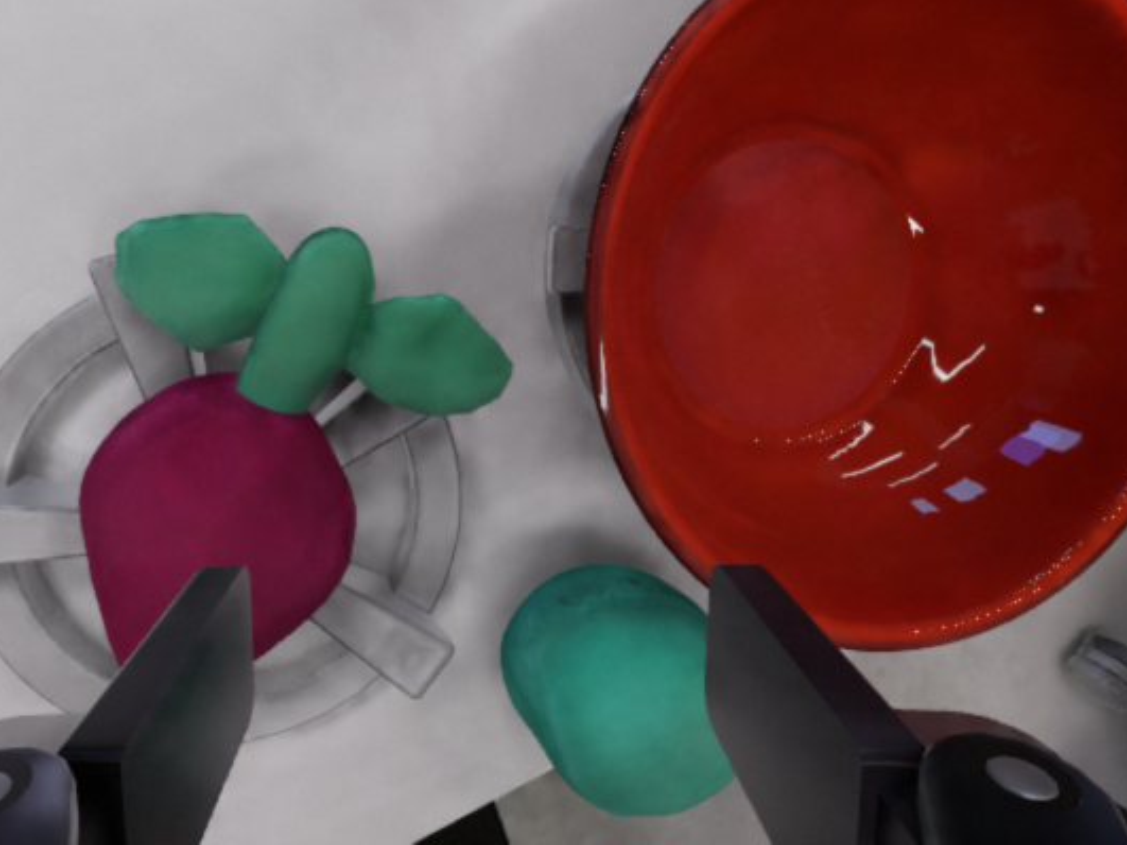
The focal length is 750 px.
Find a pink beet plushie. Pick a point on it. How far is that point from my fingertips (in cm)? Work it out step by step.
Where the fingertips would meet: at (481, 620), depth ≈ 10.3 cm
Pink beet plushie: at (175, 470), depth ≈ 14.6 cm
Forward = object depth - fingertip depth = 14.6 - 10.3 = 4.3 cm
Right of the fingertips ≈ -5.8 cm
Down from the fingertips ≈ -1.3 cm
Total distance = √(forward² + right² + down²) = √(4.3² + (-5.8)² + (-1.3)²) = 7.3 cm
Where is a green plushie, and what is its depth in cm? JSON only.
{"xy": [588, 708], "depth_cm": 18.2}
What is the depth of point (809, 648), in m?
0.075
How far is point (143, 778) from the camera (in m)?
0.065
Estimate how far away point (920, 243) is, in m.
0.215
